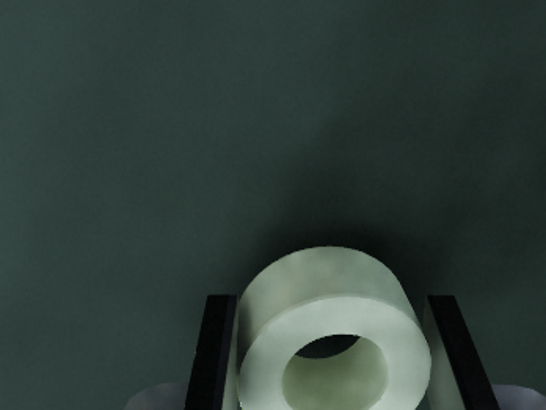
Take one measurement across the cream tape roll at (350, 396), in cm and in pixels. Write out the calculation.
True size ≈ 4.2 cm
Opposite edges: (237, 350), (429, 350)
Size in pixels = 429 - 237 = 192 px
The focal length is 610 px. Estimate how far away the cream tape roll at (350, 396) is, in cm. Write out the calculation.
Distance from the camera = focal length × true size / size in pixels = 610 × 4.2 / 192 = 13.3 cm
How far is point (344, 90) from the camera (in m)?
0.143
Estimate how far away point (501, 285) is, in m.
0.164
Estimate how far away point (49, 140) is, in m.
0.143
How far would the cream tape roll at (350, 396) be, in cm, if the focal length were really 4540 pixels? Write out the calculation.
Distance from the camera = focal length × true size / size in pixels = 4540 × 4.2 / 192 = 99.3 cm
